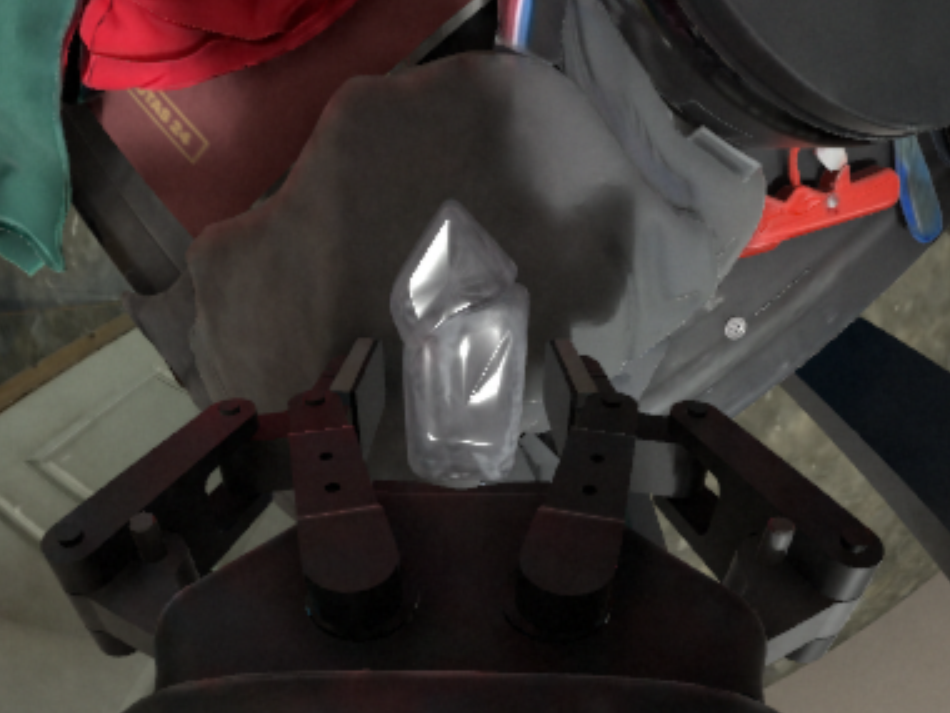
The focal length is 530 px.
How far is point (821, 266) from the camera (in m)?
0.21
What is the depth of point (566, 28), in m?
0.16
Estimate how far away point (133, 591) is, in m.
0.06
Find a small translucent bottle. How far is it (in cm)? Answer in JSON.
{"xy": [481, 384], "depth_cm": 14.9}
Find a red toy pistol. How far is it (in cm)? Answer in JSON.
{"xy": [796, 198], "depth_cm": 19.2}
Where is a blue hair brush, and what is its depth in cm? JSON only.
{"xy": [913, 181], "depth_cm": 18.3}
